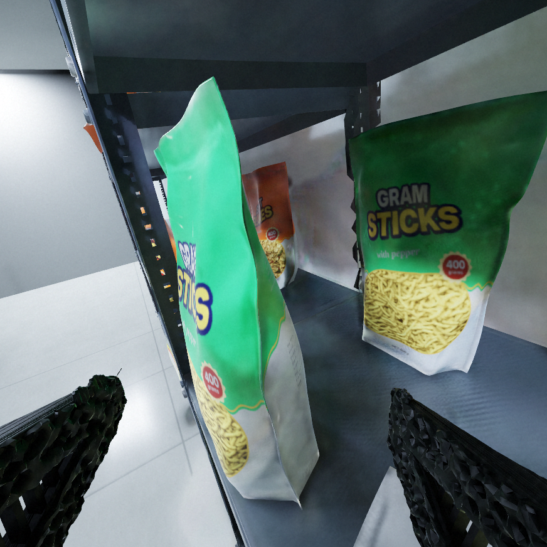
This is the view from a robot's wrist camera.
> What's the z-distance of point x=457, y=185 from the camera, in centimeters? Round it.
25 cm
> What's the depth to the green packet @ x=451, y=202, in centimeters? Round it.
25 cm
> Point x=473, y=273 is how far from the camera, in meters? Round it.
0.26 m
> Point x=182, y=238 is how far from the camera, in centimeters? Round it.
21 cm
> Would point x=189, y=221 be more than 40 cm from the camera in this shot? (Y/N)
N
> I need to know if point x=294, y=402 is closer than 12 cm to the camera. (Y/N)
N
